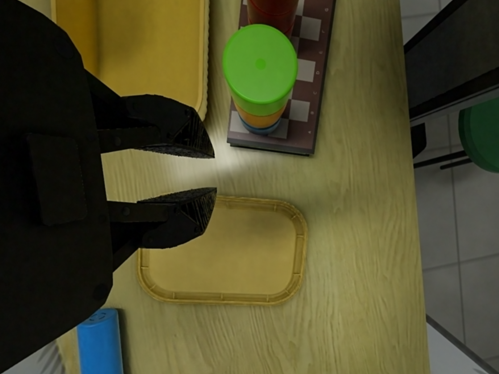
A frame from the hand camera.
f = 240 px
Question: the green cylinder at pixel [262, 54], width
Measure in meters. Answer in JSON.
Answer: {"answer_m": 0.054}

